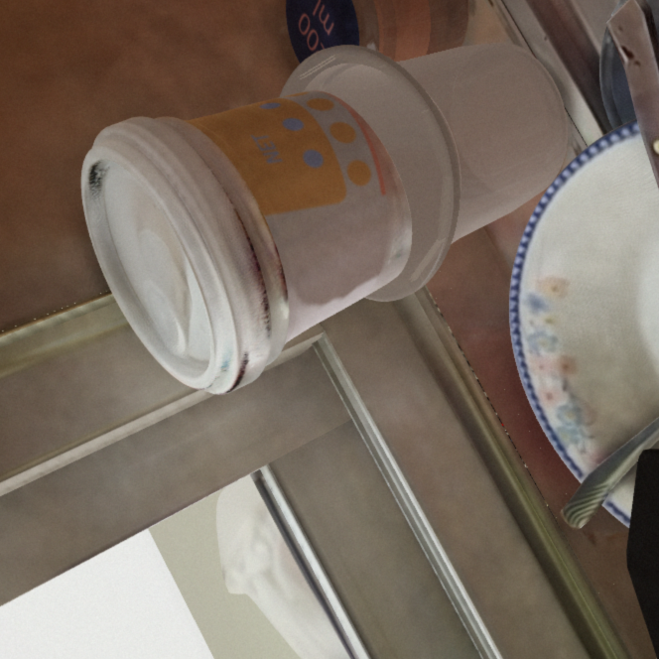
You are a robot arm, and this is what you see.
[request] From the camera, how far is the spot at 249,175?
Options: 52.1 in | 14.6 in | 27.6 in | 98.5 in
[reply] 14.6 in
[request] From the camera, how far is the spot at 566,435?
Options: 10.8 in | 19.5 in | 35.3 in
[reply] 19.5 in
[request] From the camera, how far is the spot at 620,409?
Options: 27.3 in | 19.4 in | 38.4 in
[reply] 19.4 in
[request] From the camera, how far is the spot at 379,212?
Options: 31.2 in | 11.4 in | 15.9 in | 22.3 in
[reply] 15.9 in
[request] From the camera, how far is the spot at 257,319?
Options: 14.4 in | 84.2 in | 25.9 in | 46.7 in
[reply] 14.4 in
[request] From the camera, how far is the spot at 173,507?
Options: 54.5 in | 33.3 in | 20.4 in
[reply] 20.4 in
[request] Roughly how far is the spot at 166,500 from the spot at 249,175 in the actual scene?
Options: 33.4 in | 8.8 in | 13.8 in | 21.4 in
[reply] 8.8 in
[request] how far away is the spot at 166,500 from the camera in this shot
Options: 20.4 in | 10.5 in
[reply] 20.4 in
